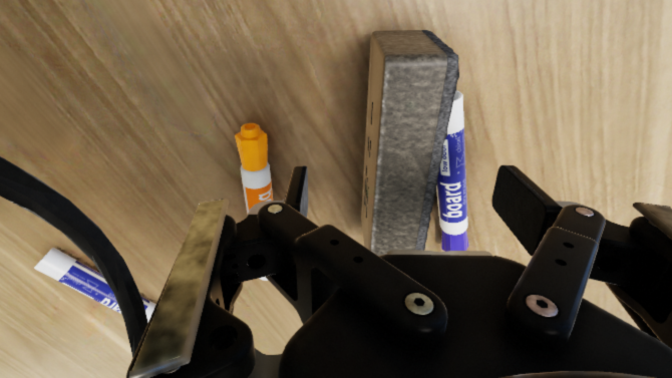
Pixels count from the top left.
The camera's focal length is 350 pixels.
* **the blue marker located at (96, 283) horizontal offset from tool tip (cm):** left: 21.0
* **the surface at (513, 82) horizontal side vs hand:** right
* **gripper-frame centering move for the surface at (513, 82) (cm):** right: 6.6, up: 3.7
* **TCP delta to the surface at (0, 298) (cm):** left: 31.4, down: 15.3, forward: 5.7
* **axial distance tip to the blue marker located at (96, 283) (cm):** 4.2
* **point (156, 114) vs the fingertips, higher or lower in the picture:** higher
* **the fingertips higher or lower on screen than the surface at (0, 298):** higher
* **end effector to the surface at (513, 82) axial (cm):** 3.6
